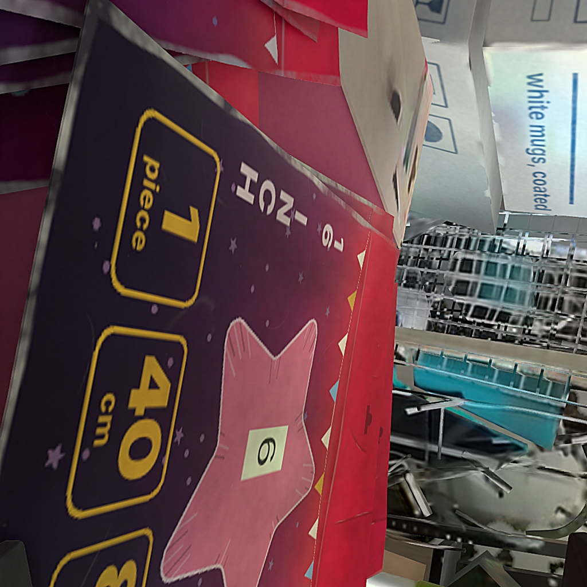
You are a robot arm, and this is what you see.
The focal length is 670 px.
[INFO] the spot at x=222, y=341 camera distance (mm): 183
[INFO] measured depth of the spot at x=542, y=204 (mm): 856
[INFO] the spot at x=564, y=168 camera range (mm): 771
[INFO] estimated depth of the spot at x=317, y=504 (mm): 275
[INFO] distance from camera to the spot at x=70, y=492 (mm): 133
